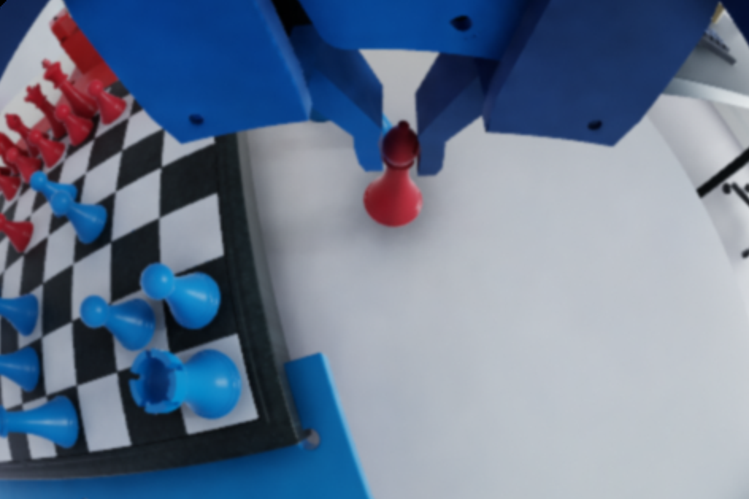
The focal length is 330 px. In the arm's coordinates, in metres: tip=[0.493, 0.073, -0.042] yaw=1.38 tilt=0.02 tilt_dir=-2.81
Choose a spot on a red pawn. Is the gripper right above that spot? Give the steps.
Red pawn: pixel (21, 237)
Going straight down, the gripper lands at: (358, 214)
Gap right in the image ≈ -0.150 m
Gap up in the image ≈ -0.012 m
Image right, in the arm's axes = (cos(yaw), sin(yaw)) = (cos(1.38), sin(1.38)) = (0.190, 0.982)
Image up, in the arm's axes = (-sin(yaw), cos(yaw)) = (-0.982, 0.190)
Move = gap right * image right + gap up * image up = -0.150 * (0.190, 0.982) + (-0.012) * (-0.982, 0.190) = (-0.017, -0.150) m
New position = tip + move = (0.493, 0.073) + (-0.017, -0.150) = (0.476, -0.077) m
Length of the move = sqrt((-0.017)^2 + (-0.150)^2) = 0.151 m
Lined up (within 0.02 m)? 0.151 >= 0.02, so no
